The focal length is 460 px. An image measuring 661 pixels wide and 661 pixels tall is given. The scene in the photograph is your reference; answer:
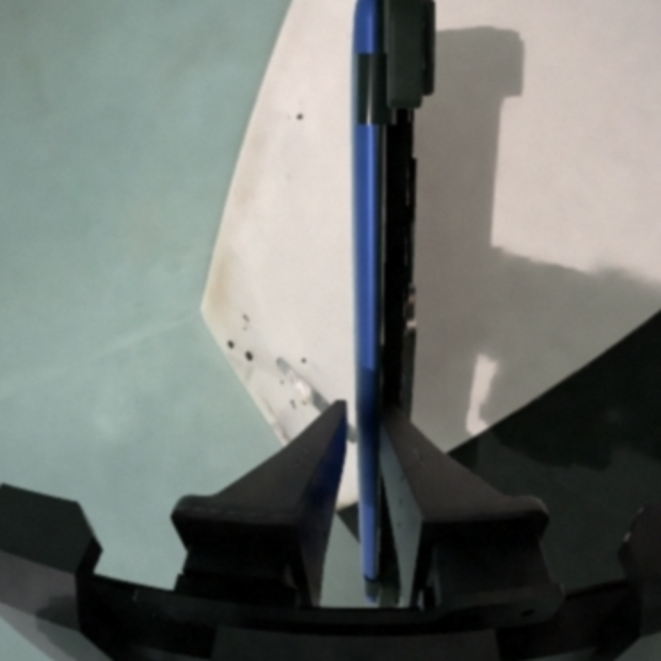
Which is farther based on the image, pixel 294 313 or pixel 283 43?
pixel 294 313

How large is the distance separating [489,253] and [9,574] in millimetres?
238

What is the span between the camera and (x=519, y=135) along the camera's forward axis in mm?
190

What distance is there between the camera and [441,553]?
88 mm

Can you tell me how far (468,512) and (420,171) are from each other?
20.3cm

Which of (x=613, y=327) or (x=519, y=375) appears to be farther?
(x=519, y=375)

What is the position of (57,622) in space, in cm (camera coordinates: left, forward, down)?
(5.7, 7.0, 6.0)

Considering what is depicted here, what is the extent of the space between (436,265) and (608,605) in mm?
207

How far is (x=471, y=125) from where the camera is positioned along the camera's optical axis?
207mm

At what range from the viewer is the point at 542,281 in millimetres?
211

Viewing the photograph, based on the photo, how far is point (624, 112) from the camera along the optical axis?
0.485ft

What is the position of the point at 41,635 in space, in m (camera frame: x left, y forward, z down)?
(0.070, 0.079, 0.074)

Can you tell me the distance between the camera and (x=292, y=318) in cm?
40.6

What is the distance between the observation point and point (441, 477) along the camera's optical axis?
0.10 meters

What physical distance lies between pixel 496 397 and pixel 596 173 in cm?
14.4

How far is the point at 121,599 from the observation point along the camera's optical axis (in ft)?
0.31

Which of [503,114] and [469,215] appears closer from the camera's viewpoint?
[503,114]

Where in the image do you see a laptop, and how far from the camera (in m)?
(393, 64), 0.086 m
